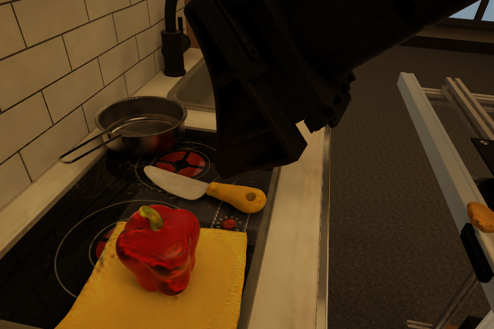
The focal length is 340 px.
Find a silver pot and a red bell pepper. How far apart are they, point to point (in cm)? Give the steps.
Silver pot: pixel (149, 123), depth ≈ 42.3 cm
Red bell pepper: pixel (146, 245), depth ≈ 19.7 cm
Difference across the image ≈ 12.9 cm
Depth difference = 42.3 - 19.7 = 22.6 cm
Straight-line distance = √(difference across the image² + depth difference²) = √(12.9² + 22.6²) = 26.0 cm
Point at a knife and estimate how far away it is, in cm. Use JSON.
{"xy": [254, 203], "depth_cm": 29.8}
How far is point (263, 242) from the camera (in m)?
0.279
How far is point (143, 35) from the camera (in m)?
0.504
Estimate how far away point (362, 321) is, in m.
0.974
